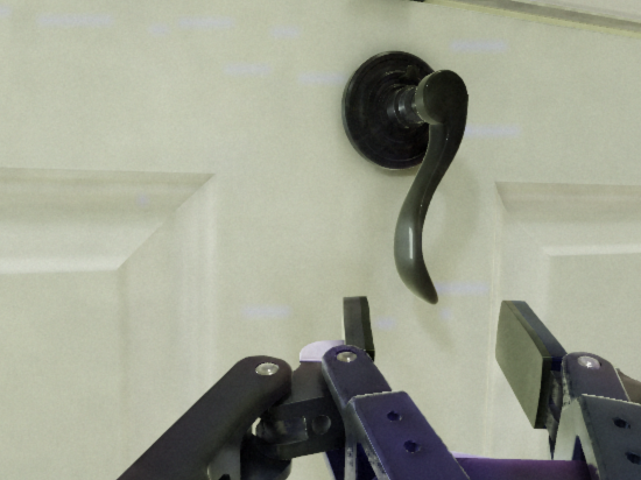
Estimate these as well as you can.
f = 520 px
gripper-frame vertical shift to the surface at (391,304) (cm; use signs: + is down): 4.7
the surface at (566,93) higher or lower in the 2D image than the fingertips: higher
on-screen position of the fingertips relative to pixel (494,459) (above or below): above
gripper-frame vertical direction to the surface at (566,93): up
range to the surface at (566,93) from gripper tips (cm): 24.1
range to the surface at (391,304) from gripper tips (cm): 13.7
